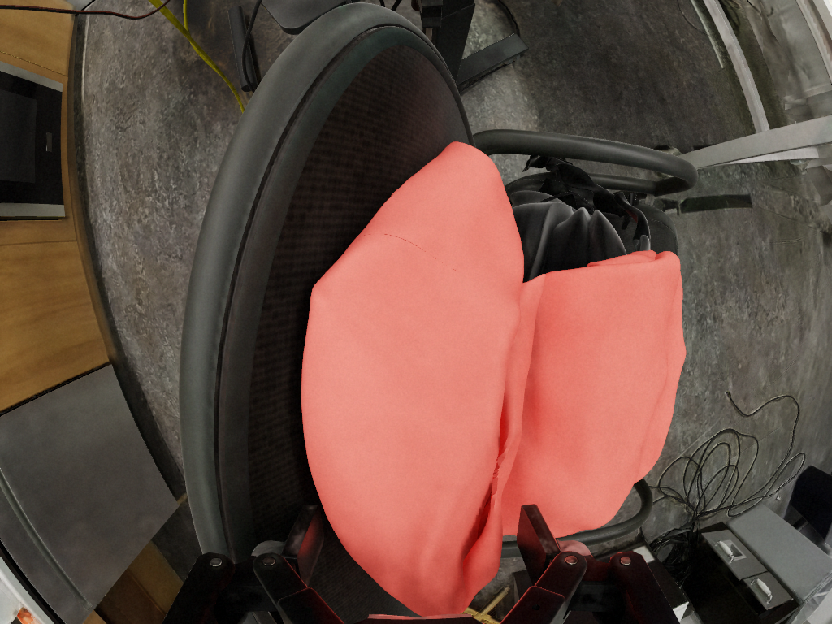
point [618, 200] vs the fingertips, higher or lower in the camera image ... higher
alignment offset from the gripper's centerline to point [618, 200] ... right 0.256 m, up 0.217 m
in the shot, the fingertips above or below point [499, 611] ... above
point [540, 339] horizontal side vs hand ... right
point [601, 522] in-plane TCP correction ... right 0.109 m, down 0.034 m
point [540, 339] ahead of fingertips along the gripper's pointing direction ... 0.044 m
